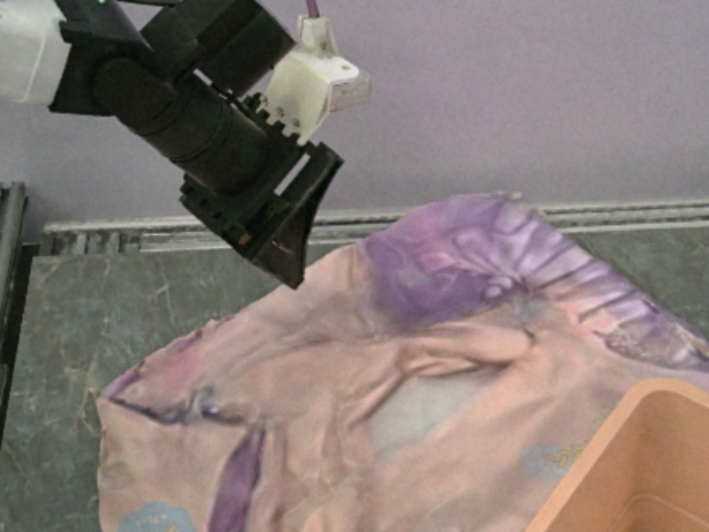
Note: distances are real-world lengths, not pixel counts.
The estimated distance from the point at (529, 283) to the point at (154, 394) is 330 mm.
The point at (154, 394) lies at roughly 1067 mm from the camera.
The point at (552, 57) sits 1165 mm from the camera.
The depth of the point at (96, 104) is 838 mm.
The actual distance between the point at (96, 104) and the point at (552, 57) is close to 474 mm.
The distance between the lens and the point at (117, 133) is 1210 mm.
